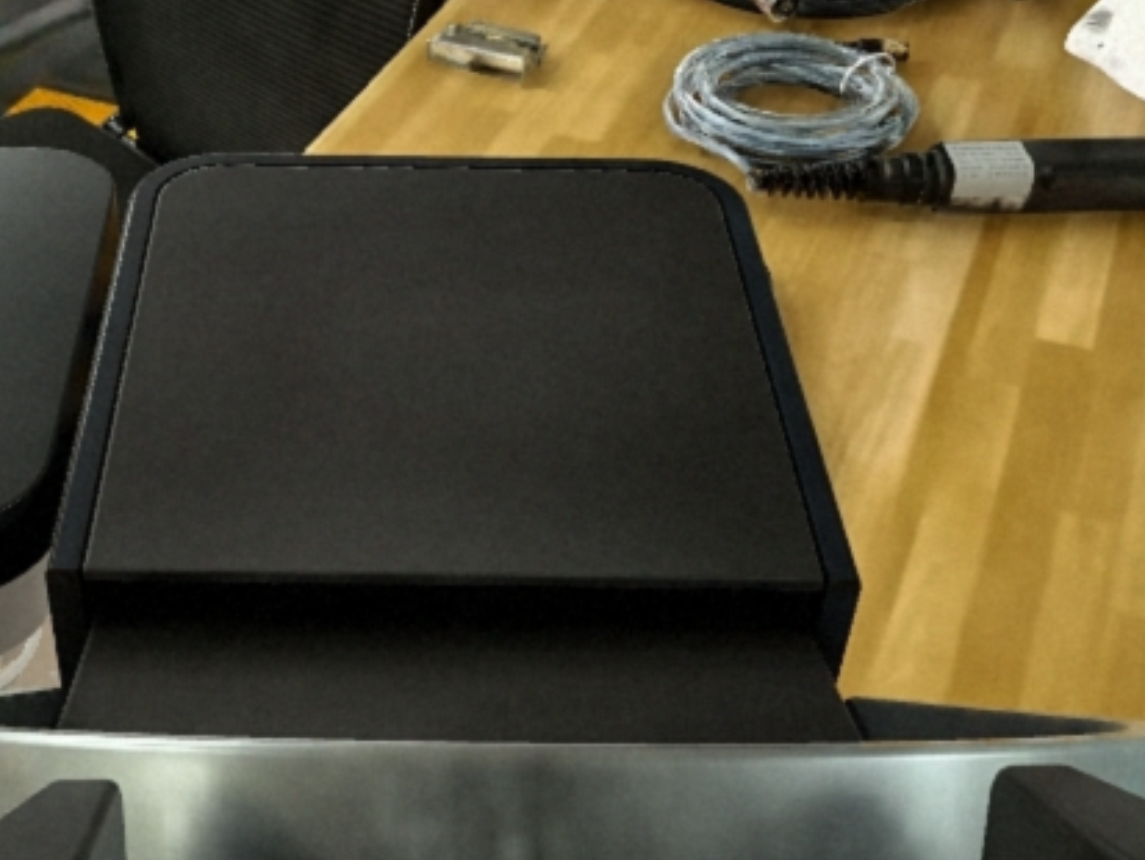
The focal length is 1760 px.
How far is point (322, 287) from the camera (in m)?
0.316
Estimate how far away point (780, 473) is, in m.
0.277
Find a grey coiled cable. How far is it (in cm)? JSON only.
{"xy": [716, 117], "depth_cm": 96.7}
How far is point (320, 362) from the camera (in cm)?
29.9
